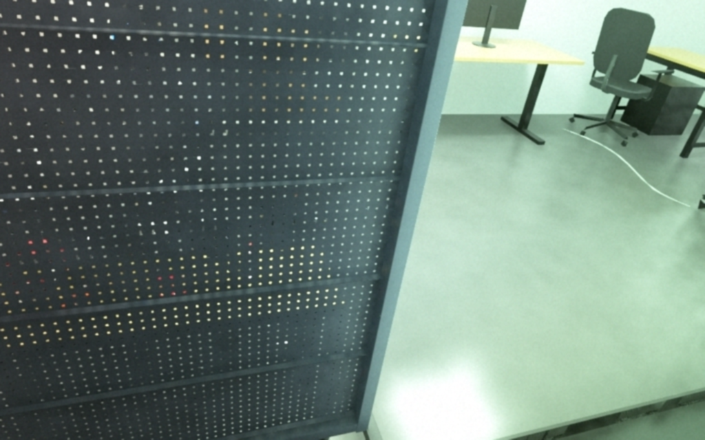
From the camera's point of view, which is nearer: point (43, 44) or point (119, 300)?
point (43, 44)
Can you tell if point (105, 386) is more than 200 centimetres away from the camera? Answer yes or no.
no
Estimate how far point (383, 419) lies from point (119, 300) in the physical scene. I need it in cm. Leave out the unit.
107.2
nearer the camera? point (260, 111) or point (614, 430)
point (260, 111)
